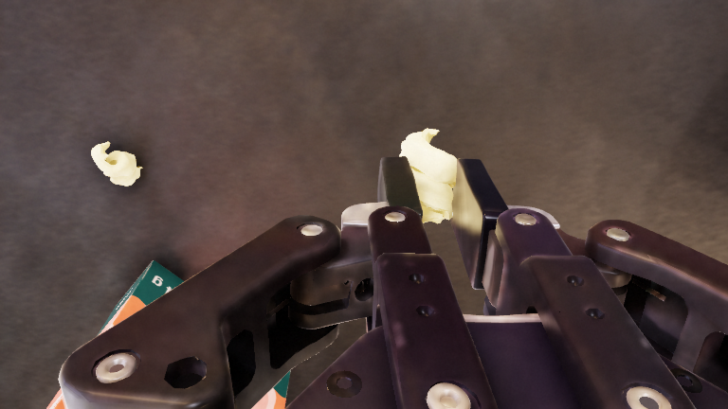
Input: Does the surface at [153, 45] sit beyond the 15 centimetres mark from the camera? (Y/N)
Output: Y
Input: The surface at [11, 195] and the surface at [516, 73]: distance?
Output: 25.8 centimetres
Input: Is the surface at [650, 108] farther from the camera than the surface at [627, 355], or is it the other way around?
Output: the surface at [650, 108]
Input: The surface at [26, 197] is how far from the camera?
Output: 28.8 centimetres
Input: Is distance camera to the surface at [156, 123] smaller than 20 centimetres? (Y/N)
Output: N
Input: Judging from the image, how far is the surface at [153, 45] from the surface at [156, 123]?
Output: 3.7 centimetres
Input: Camera-to-surface at [516, 73] range?
Output: 26.4 centimetres
Input: Please report the distance between the lens and the surface at [11, 195].
Output: 28.8 centimetres
